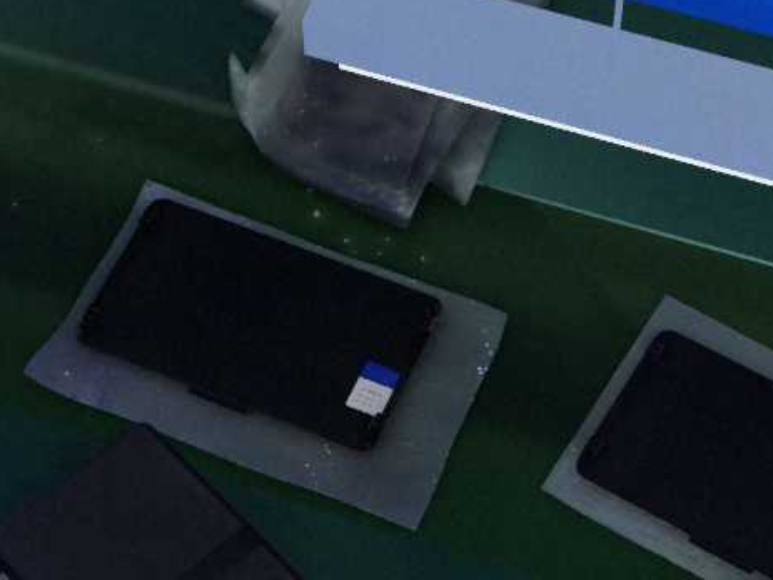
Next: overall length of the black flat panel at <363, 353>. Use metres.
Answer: From one end to the other, the black flat panel at <363, 353> is roughly 0.34 m.
